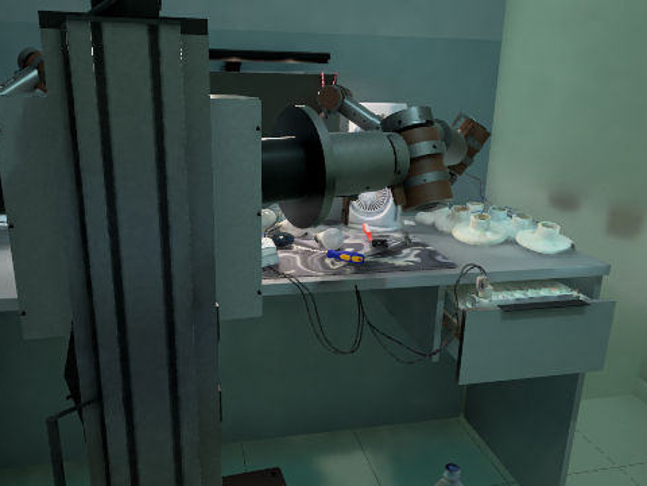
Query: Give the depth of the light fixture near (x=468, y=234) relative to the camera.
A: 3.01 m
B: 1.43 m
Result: B
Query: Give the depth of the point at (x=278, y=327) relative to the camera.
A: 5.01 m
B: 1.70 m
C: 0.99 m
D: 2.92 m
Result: B
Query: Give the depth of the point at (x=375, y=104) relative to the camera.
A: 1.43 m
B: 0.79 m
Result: A
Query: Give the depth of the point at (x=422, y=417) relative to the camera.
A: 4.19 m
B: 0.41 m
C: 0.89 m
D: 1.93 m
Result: D
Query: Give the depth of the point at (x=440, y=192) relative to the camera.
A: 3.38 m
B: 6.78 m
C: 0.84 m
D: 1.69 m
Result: C
